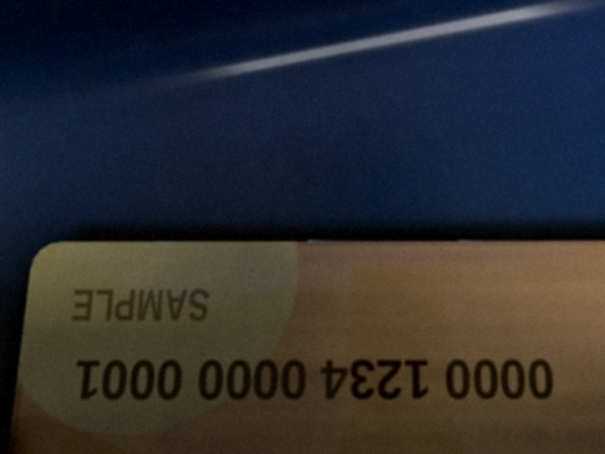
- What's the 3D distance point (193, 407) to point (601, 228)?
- Roughly 5.4 cm.
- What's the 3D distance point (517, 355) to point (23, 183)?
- Roughly 6.5 cm.
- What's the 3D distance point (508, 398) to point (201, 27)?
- Roughly 5.8 cm.
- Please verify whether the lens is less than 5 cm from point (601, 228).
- No.
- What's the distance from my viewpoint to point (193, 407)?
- Roughly 8.8 cm.
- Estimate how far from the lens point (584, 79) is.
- Roughly 9.9 cm.
